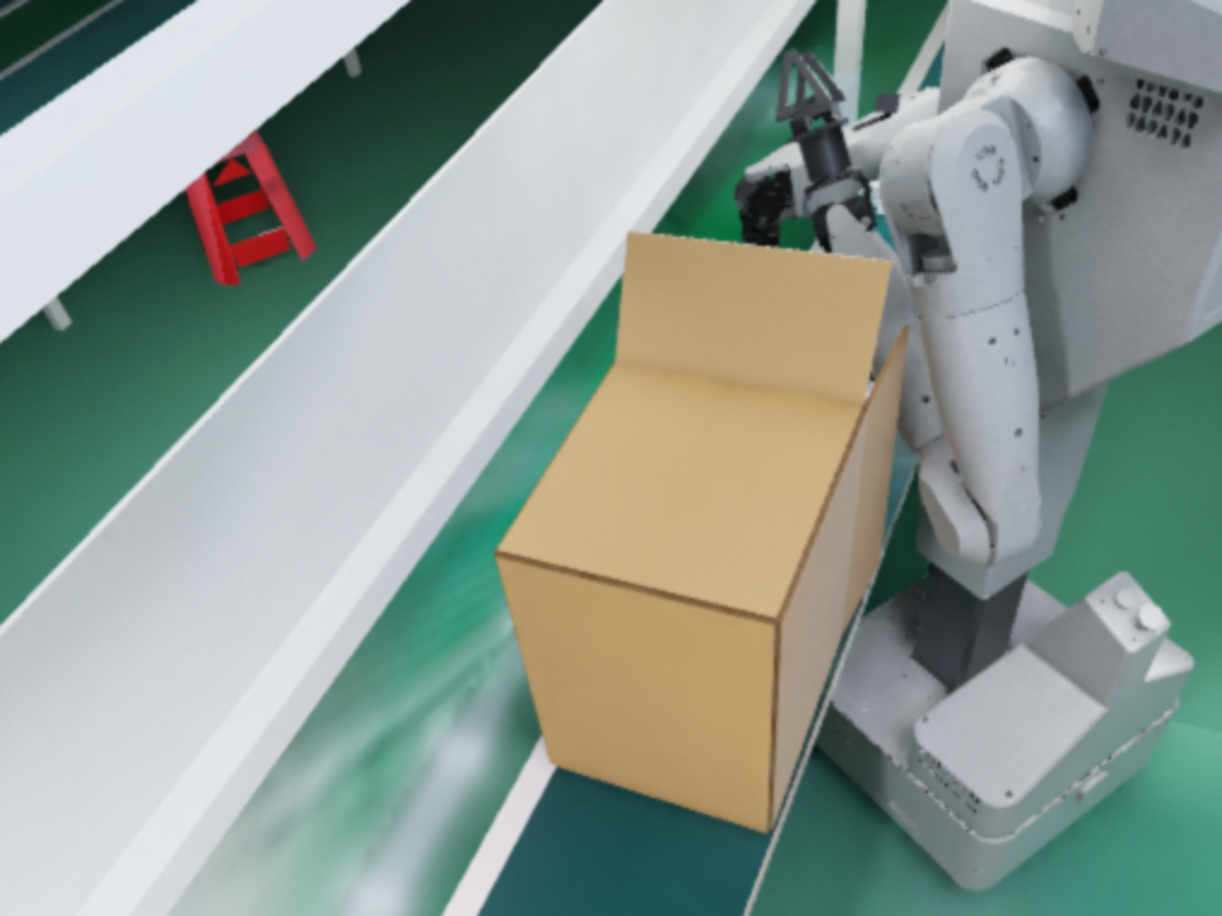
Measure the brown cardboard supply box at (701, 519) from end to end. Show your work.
Physical span ≈ 67.4 cm
Opposite edges: (597, 778), (810, 251)
Apparent span = √((810 − 597)² + (778 − 251)²) = 568 px
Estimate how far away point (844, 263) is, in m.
1.09
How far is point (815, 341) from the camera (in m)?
1.14
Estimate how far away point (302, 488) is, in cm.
115.1
